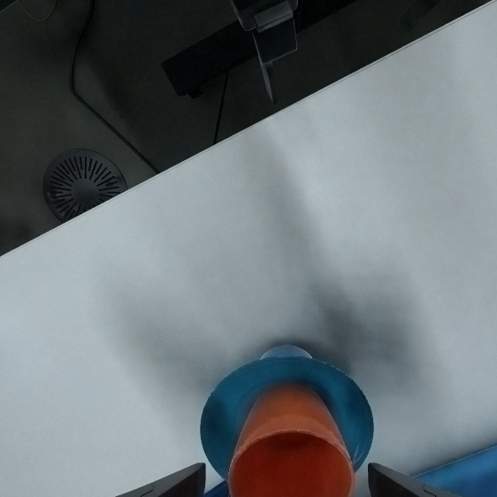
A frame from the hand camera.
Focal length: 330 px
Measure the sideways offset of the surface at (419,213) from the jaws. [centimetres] right 8.4cm
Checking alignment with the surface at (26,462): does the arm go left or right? left
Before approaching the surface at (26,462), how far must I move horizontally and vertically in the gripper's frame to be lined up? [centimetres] left 19.8cm, down 5.9cm
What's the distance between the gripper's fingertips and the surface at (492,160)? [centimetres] approx. 20.4cm
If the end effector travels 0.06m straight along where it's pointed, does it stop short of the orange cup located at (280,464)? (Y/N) N
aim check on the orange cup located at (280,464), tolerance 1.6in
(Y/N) Y
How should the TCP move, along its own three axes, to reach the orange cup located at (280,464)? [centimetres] left 0.3cm, down 1.7cm, forward 3.4cm
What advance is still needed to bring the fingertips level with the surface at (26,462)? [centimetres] approx. 10.6cm
